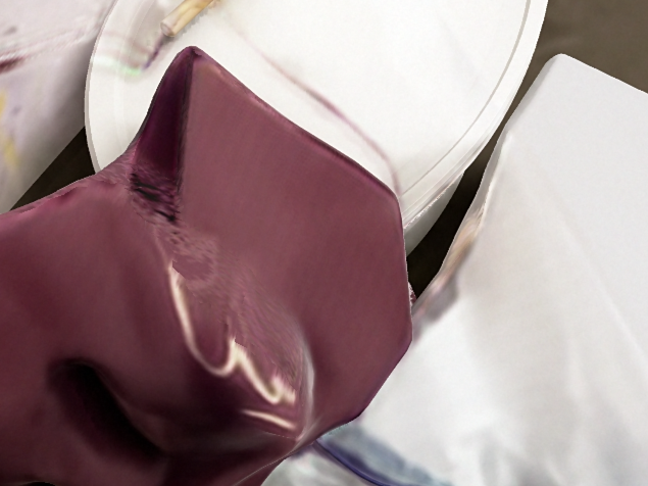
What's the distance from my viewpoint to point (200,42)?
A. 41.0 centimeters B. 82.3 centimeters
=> A. 41.0 centimeters
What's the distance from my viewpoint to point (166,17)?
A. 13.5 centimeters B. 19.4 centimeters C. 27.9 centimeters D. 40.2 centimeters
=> D. 40.2 centimeters
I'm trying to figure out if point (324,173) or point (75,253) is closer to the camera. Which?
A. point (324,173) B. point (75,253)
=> B. point (75,253)
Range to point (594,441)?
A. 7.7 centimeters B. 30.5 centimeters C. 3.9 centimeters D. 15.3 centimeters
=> B. 30.5 centimeters
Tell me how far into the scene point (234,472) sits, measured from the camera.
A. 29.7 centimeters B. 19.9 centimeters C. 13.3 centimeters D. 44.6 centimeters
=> A. 29.7 centimeters
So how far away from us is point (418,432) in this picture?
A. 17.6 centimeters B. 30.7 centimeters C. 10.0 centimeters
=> B. 30.7 centimeters
